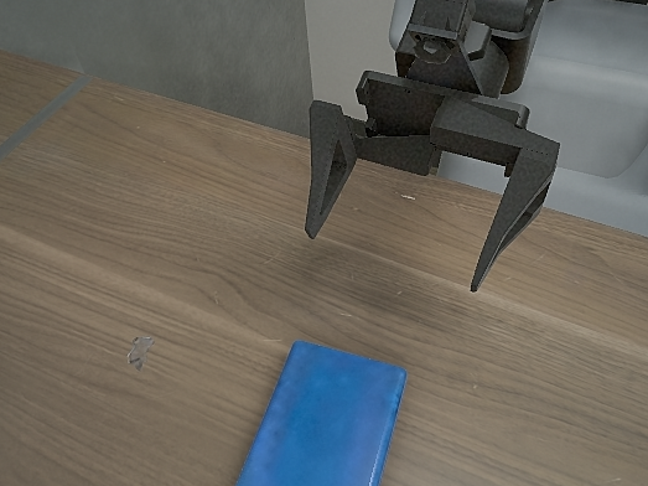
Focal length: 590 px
Q1. does the blue case @ x=319, y=406 exceed 20 in in distance from the camera
A1. No

Q2. Measure the point at x=466, y=104 to the blue case @ x=319, y=406, straight line.
A2. 8.3 in

Q3. Can you tell me which is farther away, the point at x=37, y=68 or the point at x=466, y=104?
A3. The point at x=37, y=68

Q4. Guess how far the point at x=437, y=336 is from the lens.
A4. 17.4 in

